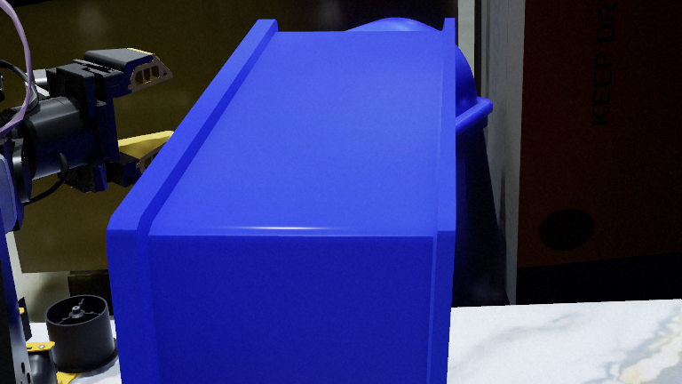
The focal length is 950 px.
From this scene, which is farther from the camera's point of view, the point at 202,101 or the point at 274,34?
the point at 274,34

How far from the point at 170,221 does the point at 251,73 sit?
33.0 centimetres

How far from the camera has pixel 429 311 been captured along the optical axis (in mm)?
571

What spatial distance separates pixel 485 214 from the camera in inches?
88.36

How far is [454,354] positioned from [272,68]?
44.3 cm

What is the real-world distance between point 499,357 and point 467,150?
42.52 inches

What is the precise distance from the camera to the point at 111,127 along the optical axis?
0.744 meters

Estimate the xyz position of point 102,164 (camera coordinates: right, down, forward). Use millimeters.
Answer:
(-190, -22, 756)

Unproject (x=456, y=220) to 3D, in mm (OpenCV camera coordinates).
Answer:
(262, 65, 2144)

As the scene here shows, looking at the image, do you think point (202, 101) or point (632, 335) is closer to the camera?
point (202, 101)

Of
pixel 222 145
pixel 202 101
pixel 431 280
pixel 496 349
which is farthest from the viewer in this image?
pixel 496 349

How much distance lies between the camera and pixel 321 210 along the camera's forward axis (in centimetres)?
59.0

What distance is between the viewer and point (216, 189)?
630mm

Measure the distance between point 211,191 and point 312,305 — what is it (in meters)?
0.108

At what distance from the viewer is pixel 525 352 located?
1.137 meters

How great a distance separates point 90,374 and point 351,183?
0.639 metres

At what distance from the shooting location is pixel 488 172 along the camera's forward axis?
224.3cm

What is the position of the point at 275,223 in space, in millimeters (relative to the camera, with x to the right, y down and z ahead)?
(-40, 19, 575)

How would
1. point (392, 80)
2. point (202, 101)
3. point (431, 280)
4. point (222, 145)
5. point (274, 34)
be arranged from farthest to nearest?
point (274, 34), point (392, 80), point (202, 101), point (222, 145), point (431, 280)

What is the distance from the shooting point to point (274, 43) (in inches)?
39.04

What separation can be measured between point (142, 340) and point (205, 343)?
1.55 inches

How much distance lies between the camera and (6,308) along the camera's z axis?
0.409 meters

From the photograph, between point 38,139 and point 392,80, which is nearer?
point 38,139
